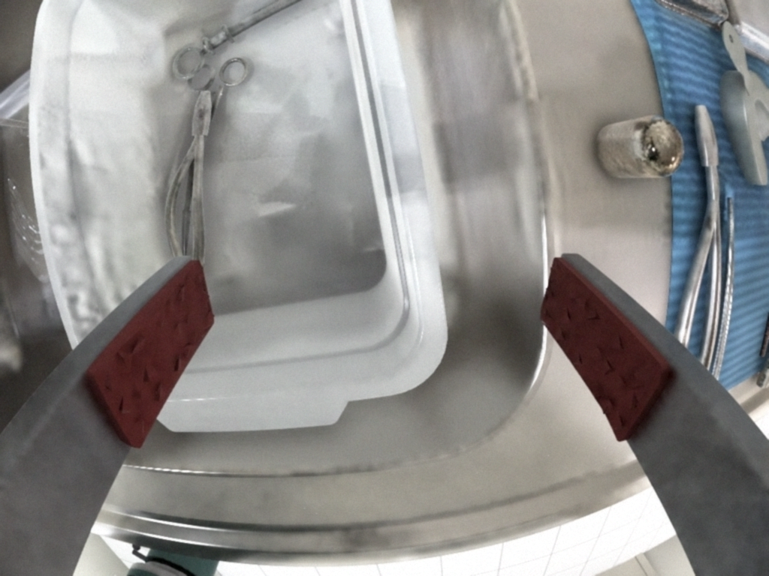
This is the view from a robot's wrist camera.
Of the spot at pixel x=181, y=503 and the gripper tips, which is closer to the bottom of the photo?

The spot at pixel x=181, y=503 is nearer the bottom of the photo than the gripper tips.

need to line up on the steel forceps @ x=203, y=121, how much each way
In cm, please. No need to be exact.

12 cm to the left and 4 cm up in the gripper's frame.

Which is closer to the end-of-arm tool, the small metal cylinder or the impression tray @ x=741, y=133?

The small metal cylinder is nearer.

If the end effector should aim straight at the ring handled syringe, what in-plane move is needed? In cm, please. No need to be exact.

About 11 cm to the left and 11 cm up.

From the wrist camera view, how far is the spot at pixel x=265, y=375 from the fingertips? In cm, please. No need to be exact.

11 cm.

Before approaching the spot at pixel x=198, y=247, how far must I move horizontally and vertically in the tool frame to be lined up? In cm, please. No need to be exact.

Aligning the claw with the spot at pixel x=198, y=247 in the end effector's frame takes 13 cm to the left and 5 cm down.

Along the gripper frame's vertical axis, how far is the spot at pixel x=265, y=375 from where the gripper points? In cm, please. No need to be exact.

In the gripper's own frame, the vertical correction needed to align with the spot at pixel x=265, y=375 is 8 cm down.

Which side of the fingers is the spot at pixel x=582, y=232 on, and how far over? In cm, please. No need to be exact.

8 cm to the right, more or less.

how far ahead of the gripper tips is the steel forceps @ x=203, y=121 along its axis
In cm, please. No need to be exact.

Roughly 18 cm ahead of the tips.

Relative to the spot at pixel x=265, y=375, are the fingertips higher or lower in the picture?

In the picture, the fingertips appear higher than the spot at pixel x=265, y=375.

